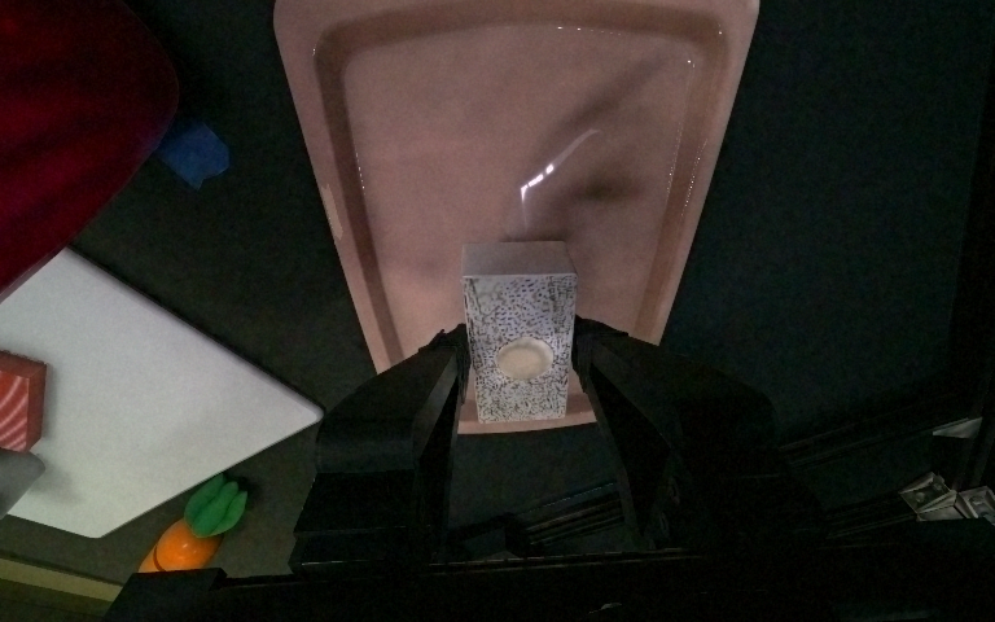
Relative to my fingers, the orange toy carrot near column 188, row 552 is on my left.
For the fingers to line up with the white cutting board near column 127, row 439, the hand should shift 239 mm to the left.
Measured along the approach axis, the fingertips are short of the orange toy carrot near column 188, row 552 by 17 mm.
Counting only the direction the gripper points, the white cutting board near column 127, row 439 is ahead of the jaw tips by 38 mm.
